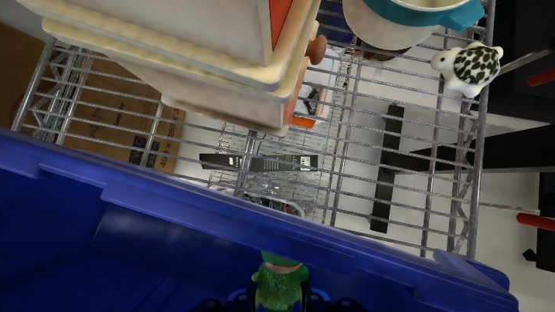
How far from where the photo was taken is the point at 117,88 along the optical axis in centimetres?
58.4

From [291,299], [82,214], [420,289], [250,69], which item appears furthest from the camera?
[82,214]

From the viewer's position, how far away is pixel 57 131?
21.2 centimetres

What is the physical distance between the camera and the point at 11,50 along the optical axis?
22.23 inches

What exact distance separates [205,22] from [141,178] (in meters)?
0.065

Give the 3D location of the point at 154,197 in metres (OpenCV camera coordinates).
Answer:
(-0.044, 0.015, 0.064)

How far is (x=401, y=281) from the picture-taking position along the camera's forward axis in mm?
60

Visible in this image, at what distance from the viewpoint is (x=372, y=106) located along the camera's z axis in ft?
3.072

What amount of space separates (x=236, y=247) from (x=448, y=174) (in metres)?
1.160

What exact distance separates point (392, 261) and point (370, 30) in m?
0.229

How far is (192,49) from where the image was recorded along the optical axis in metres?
0.088

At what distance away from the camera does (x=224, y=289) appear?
18.5 centimetres

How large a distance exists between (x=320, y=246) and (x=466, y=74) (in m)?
0.263

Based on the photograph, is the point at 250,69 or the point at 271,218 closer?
the point at 271,218

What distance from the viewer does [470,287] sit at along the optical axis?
0.059m

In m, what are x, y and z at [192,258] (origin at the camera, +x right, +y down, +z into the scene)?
(-0.089, 0.108, 0.189)

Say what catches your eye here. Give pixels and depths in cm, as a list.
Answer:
- white turtle toy (462, 66): 18.9 cm

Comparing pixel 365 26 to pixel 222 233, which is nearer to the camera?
pixel 222 233
